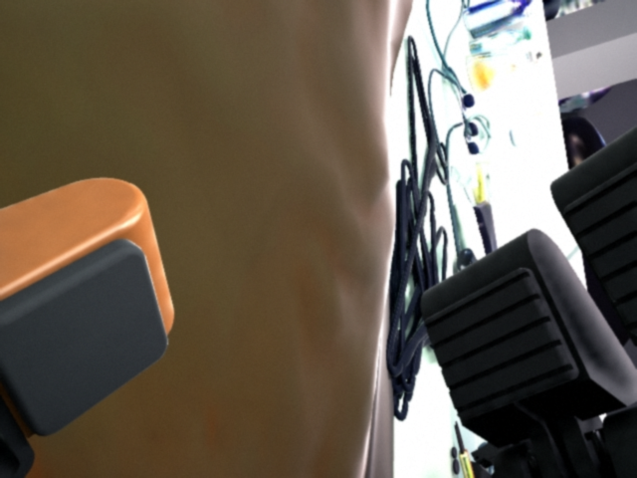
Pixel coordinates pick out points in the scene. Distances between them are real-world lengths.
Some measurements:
Between pixel (399, 88) and pixel (635, 131), how far is it?
37.7 in

Between the black hanger near (432, 153) and the thread snips near (464, 456), what's closest to the camera?
the thread snips

Length of the straight line joining the thread snips near (464, 456) and pixel (10, 323)?
26.5 in

